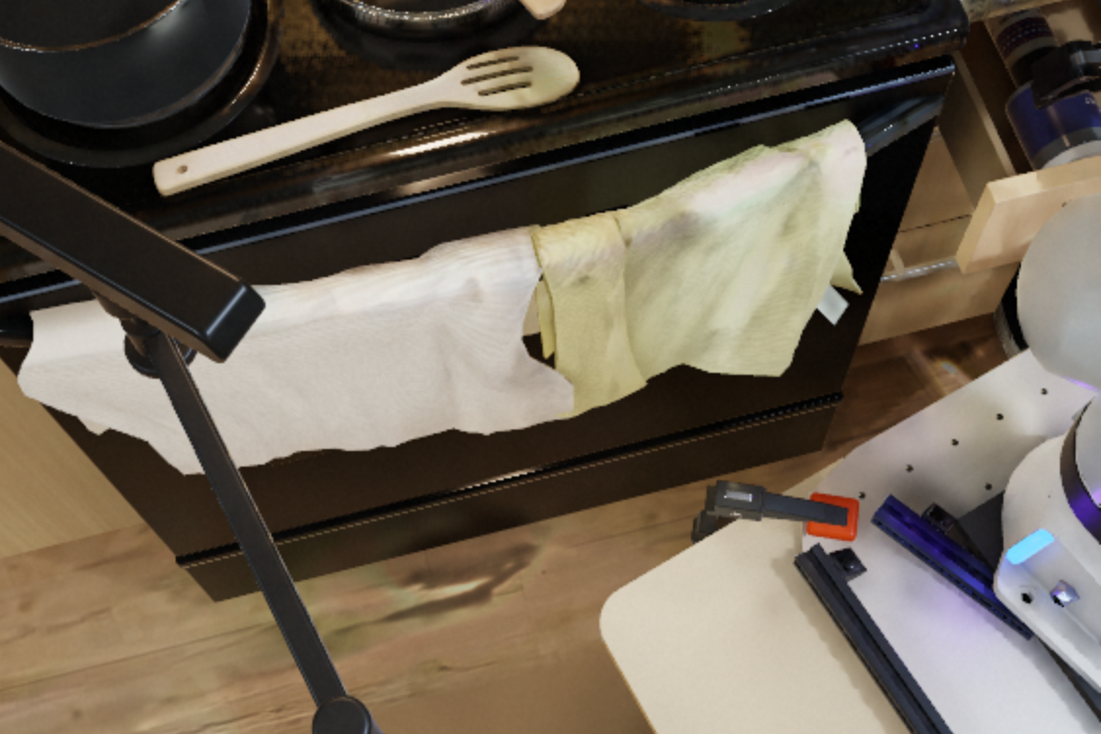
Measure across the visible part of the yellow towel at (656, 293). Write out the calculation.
True span ≈ 25.5 cm
Opposite edges: (540, 328), (845, 238)
Apparent span = √((845 − 540)² + (328 − 238)²) = 318 px
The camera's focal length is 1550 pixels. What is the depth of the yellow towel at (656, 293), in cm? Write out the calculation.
Distance = focal length × true span / apparent span = 1550 × 25.5 / 318 = 124.3 cm
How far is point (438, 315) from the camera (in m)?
1.140
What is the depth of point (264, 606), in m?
1.880
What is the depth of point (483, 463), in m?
1.636
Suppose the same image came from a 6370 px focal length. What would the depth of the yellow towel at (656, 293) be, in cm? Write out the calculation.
Distance = focal length × true span / apparent span = 6370 × 25.5 / 318 = 510.8 cm
